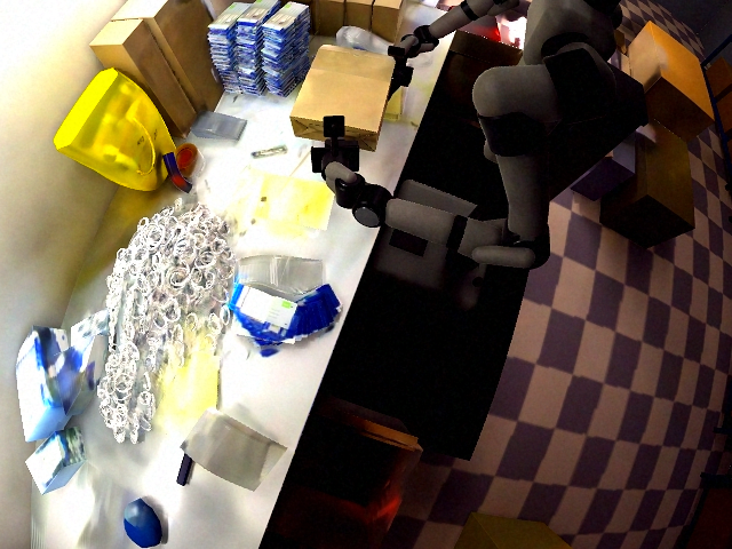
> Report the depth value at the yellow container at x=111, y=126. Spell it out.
Sixty-three centimetres
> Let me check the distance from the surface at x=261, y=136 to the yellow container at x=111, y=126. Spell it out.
Forty-four centimetres
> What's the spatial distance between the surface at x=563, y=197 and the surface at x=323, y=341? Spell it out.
One hundred sixty-four centimetres
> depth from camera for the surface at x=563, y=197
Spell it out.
One hundred seventy-five centimetres
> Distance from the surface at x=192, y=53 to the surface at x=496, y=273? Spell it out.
One hundred fifty-four centimetres
